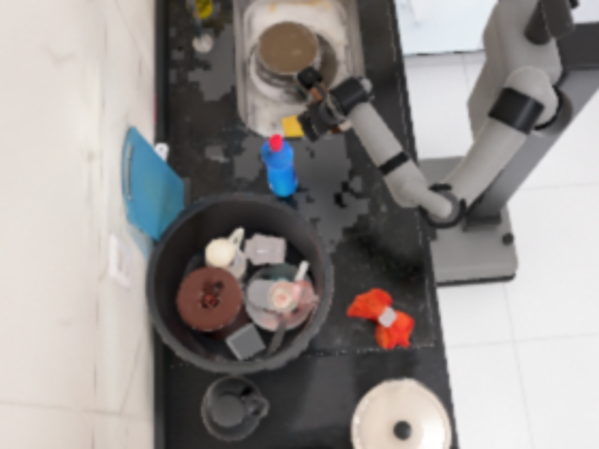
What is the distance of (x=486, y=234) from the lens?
7.265 feet

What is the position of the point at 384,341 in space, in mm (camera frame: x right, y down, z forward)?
(187, 258, 1371)

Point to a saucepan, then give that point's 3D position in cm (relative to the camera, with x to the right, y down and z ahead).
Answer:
(287,48), at (-3.3, -49.3, 174.7)

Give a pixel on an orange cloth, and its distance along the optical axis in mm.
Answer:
(388, 323), 1375 mm

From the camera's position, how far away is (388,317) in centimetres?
138.0

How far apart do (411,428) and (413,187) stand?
450 mm

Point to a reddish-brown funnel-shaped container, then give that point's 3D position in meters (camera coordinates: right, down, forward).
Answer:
(212,308), at (-0.175, 0.171, 1.275)

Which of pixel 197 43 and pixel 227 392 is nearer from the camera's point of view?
pixel 227 392

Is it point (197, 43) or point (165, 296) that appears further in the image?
point (197, 43)

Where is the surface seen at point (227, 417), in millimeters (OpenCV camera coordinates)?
(-134, 364, 1183)

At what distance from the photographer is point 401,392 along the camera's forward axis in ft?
3.85

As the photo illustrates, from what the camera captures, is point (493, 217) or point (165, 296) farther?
point (493, 217)

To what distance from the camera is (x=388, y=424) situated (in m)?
1.15

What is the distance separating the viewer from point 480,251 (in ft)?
7.20

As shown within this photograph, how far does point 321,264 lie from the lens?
131.3 centimetres

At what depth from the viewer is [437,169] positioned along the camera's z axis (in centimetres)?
230.0

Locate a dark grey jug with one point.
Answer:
[255, 405]

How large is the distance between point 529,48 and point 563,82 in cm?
16.2

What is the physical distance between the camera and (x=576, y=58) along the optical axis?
4.125ft

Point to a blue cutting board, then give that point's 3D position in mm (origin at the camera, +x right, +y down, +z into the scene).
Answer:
(159, 202), at (-300, -48, 1359)

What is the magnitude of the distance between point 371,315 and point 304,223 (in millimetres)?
262

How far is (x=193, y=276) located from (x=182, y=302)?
0.186 feet

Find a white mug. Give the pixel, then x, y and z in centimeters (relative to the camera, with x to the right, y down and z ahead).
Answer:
(223,249), at (-16.5, 5.4, 137.6)
